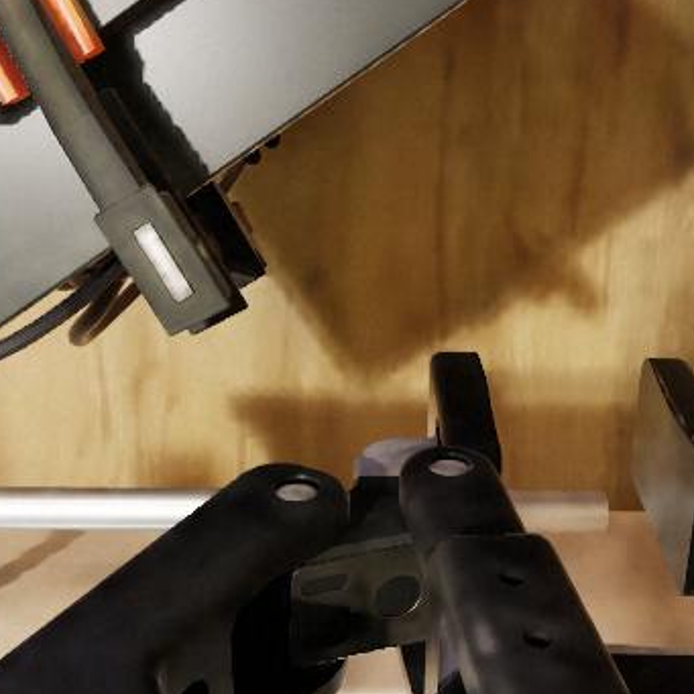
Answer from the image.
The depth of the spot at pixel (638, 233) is 100.6cm.
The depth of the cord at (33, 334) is 28.7cm.
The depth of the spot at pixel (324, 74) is 27.2cm.
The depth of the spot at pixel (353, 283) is 102.4cm.
